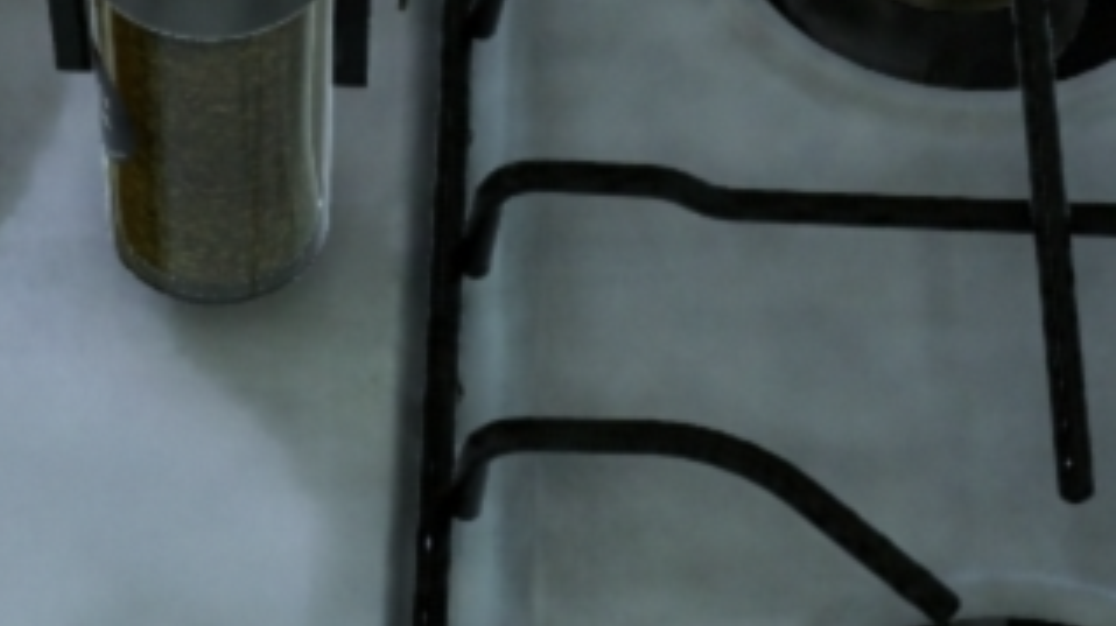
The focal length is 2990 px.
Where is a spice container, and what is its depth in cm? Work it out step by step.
Pixel: (250, 201)
Opposite edges: (101, 139), (331, 139)
Size in pixels = 331 - 101 = 230 px
True size ≈ 4.2 cm
Distance = focal length * true size / size in pixels = 2990 * 4.2 / 230 = 54.6 cm
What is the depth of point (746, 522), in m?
0.58
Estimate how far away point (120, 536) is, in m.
0.56
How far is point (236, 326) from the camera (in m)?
0.58
